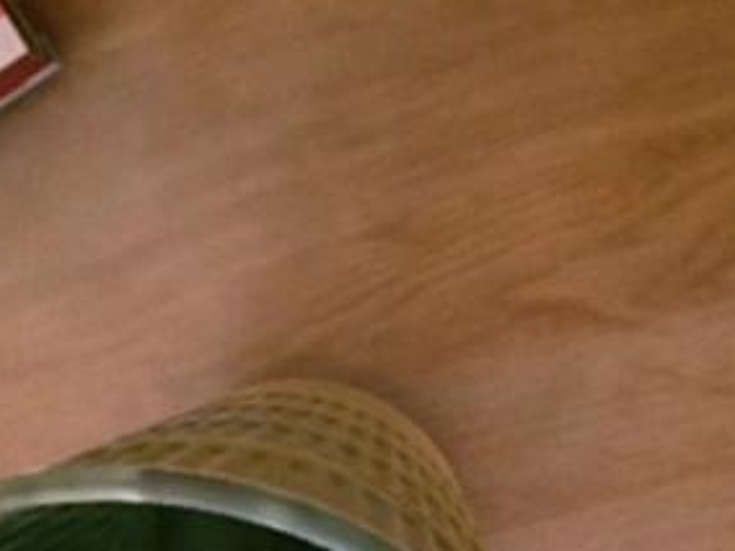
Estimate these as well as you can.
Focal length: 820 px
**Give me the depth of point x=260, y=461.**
0.116 meters.

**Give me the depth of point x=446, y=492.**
0.165 meters.

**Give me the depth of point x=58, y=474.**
0.095 meters.

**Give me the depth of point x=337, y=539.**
0.092 meters.

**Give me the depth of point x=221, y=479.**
0.094 meters.

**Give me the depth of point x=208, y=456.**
0.115 meters.

